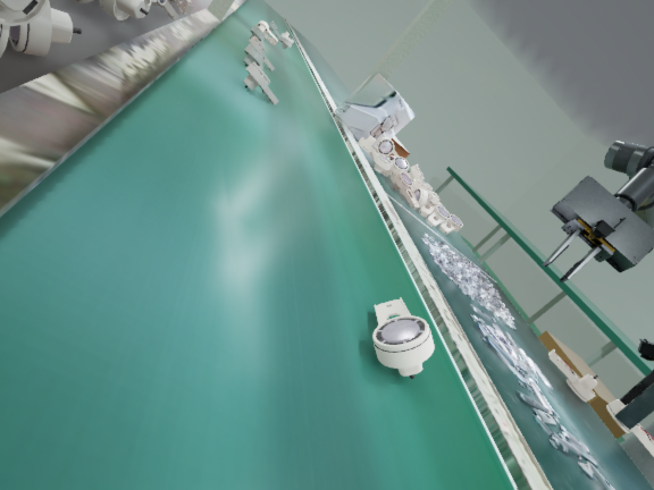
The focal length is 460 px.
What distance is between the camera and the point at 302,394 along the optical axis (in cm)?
25.7

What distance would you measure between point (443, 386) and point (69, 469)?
32.3cm

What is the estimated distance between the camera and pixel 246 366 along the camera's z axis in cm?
24.1

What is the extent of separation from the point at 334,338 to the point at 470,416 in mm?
156

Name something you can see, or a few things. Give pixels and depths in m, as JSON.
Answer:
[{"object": "white plastic housing", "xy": [402, 183], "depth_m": 1.058}, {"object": "grey metal case", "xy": [379, 107], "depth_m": 1.219}]

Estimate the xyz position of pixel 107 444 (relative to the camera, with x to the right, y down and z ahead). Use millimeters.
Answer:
(-76, 69, 158)

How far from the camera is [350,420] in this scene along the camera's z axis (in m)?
0.270

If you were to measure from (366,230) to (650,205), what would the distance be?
73.8 cm

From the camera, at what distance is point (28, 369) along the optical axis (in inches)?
6.24

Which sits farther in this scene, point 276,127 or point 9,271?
point 276,127

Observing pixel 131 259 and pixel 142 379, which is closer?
pixel 142 379

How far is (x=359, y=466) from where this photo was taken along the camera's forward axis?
0.244 metres

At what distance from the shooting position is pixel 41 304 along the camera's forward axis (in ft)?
0.596

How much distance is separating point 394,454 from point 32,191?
0.807 feet

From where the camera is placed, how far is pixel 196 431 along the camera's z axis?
7.42 inches

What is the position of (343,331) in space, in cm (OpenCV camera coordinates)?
(1.2, 6.6, 34.9)

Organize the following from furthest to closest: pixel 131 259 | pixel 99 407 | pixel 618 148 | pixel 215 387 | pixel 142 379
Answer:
pixel 618 148
pixel 131 259
pixel 215 387
pixel 142 379
pixel 99 407

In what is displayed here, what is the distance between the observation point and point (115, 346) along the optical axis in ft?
0.628
